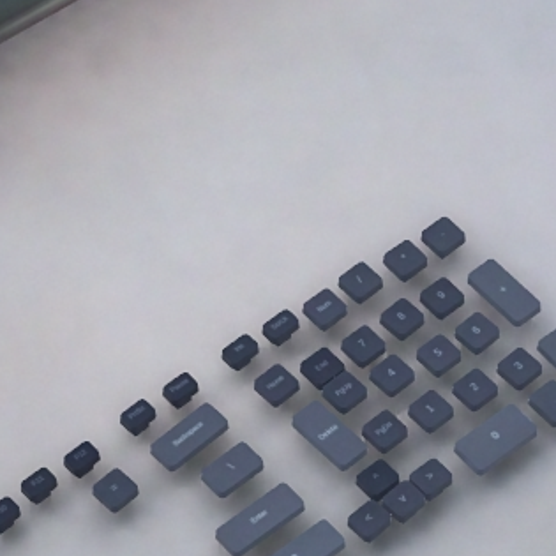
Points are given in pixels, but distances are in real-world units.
From the point at x=431, y=479 to the point at x=327, y=532 it is 5 cm.
The z-distance from the camera to the point at x=510, y=276 is 164 cm.
distance from the point at x=475, y=276 to the point at x=371, y=376 is roughly 7 cm
The camera sees the point at x=450, y=355 at a depth of 162 cm.
Straight-line distance, the point at x=32, y=23 to the point at x=510, y=276: 27 cm.
The camera is separated from the point at x=475, y=276 by 164 cm.
The point at x=431, y=479 has a depth from the camera of 158 cm.
The distance from the camera to the point at x=371, y=376 comes out to 161 cm.
